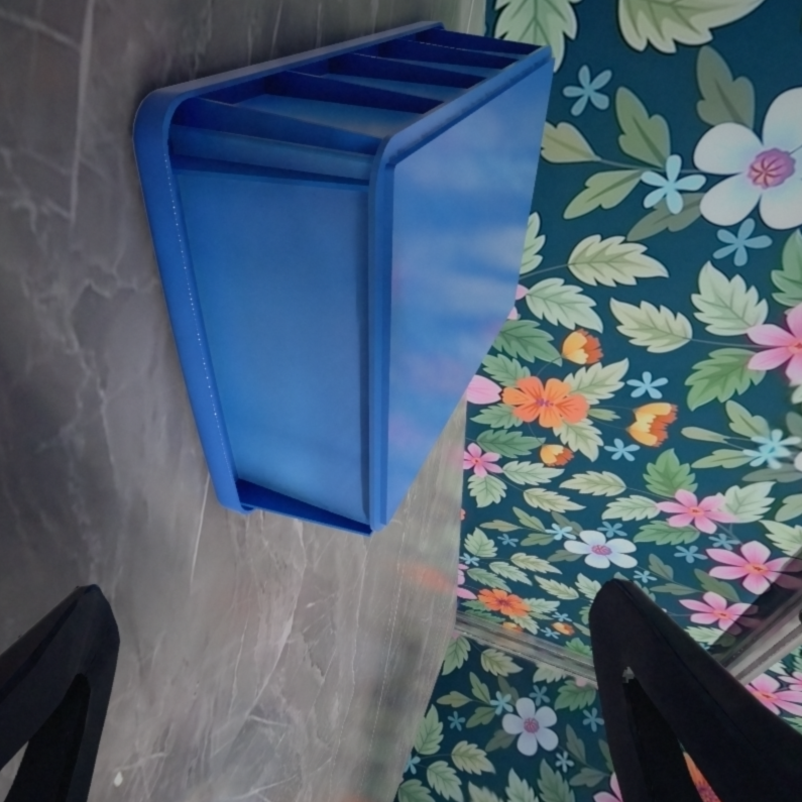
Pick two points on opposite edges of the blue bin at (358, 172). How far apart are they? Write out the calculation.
Actual size ≈ 15.9 cm
Edges: (274, 513), (353, 39)
Size in the image = √((353 − 274)² + (513 − 39)²) = 481 px
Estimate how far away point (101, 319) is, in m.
0.141
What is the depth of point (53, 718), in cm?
10.2
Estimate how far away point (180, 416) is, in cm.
17.8
